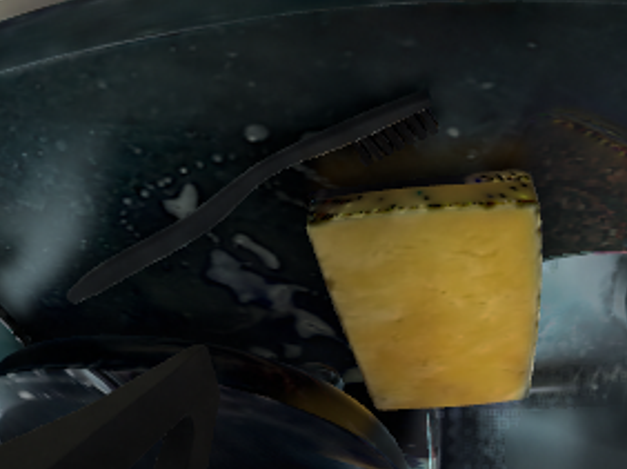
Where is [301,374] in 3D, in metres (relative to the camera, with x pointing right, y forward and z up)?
(-0.006, 0.248, -0.059)

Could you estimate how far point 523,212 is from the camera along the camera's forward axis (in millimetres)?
177

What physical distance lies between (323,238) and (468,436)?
1.132ft

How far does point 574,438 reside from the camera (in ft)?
1.508

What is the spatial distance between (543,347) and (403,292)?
32.4cm

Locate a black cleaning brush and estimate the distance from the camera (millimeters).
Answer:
(412, 123), 176 millimeters

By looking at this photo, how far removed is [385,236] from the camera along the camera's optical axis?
0.625 feet

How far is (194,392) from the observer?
0.109 metres

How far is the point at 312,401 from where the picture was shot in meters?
0.237

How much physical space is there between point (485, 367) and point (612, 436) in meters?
0.319

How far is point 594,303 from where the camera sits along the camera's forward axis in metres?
0.433

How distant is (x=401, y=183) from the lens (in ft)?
0.644

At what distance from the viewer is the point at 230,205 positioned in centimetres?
20.2

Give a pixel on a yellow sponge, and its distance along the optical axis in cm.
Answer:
[383,256], 19.6 cm

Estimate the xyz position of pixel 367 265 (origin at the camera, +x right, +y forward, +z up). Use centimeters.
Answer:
(1.9, 20.0, -1.1)
